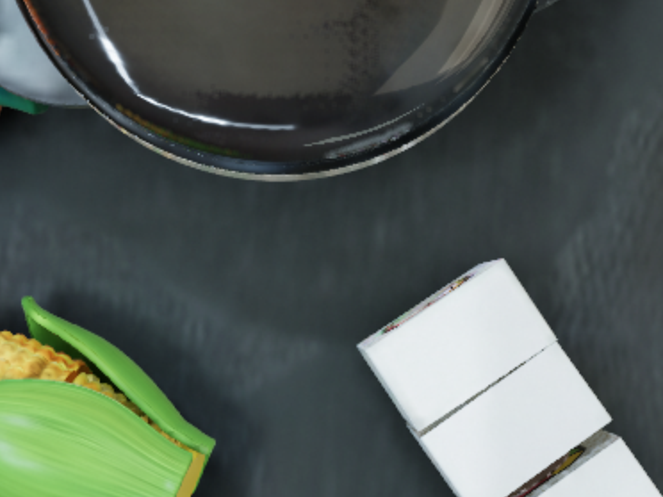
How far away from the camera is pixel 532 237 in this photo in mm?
309

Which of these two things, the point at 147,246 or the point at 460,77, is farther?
the point at 147,246

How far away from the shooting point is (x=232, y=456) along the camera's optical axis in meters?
0.304

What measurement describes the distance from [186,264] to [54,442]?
64mm

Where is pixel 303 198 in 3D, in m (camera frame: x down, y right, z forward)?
(-0.012, -0.007, 0.308)

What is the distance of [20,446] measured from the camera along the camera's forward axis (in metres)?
0.257

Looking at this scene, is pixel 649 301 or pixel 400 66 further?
pixel 649 301

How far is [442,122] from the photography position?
9.96 inches

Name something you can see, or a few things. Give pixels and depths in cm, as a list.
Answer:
- toy corn (114, 474): 26.1 cm
- white rectangular block (491, 442): 26.9 cm

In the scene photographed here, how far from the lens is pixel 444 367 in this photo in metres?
0.270

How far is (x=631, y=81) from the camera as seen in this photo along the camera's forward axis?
31.2cm

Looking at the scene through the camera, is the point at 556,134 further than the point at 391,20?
Yes

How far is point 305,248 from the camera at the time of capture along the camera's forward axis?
0.307 meters

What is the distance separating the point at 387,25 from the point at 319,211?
0.076m

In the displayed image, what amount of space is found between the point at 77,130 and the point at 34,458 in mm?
89

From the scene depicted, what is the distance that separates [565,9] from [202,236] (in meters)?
0.108

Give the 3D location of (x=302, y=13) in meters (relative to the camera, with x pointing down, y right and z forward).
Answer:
(-0.046, -0.006, 0.240)

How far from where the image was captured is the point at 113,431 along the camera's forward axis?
0.263 metres
